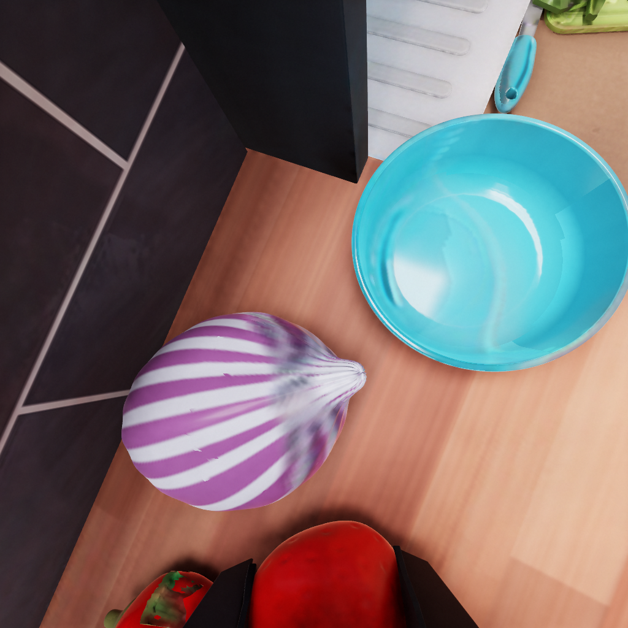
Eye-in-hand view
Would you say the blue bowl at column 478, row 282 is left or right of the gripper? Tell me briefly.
That's right.
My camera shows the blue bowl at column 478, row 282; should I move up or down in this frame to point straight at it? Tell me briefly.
Needs to go up.
